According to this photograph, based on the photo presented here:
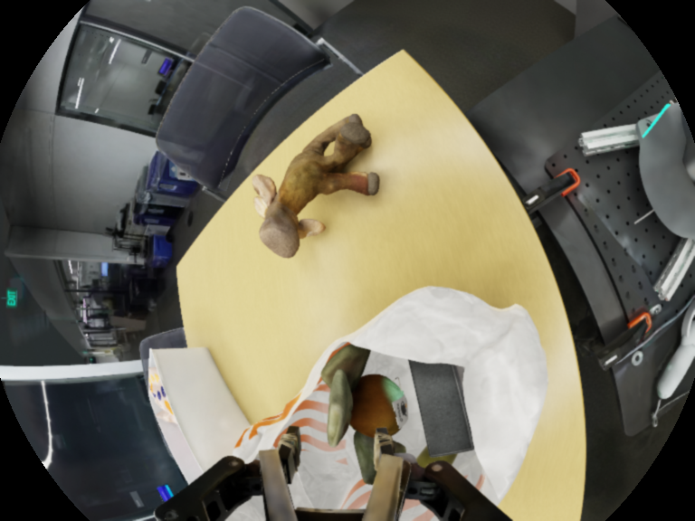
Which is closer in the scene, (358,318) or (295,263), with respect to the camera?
(358,318)

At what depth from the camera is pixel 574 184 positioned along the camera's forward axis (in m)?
0.226

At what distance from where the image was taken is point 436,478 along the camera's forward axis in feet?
0.266

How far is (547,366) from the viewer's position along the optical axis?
0.627 feet

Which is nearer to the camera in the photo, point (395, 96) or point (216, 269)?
point (395, 96)

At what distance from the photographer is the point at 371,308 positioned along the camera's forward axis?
0.319 meters

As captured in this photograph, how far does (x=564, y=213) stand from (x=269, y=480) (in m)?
0.404

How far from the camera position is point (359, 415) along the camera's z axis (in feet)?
0.734

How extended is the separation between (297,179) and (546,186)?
0.307 metres

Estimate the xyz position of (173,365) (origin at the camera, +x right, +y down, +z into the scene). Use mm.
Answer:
(-412, 249, 462)

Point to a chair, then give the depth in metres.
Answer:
[209, 143], 0.610 metres

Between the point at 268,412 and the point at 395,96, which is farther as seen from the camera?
the point at 268,412

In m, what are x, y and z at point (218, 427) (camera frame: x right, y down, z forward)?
(-0.277, 0.358, 0.411)

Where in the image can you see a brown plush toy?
(302, 174)

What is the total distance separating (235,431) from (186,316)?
0.422 meters

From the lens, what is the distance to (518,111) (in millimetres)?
285

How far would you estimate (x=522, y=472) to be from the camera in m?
0.177

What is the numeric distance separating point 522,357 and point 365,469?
204 mm

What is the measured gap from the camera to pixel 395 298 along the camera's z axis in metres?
0.301
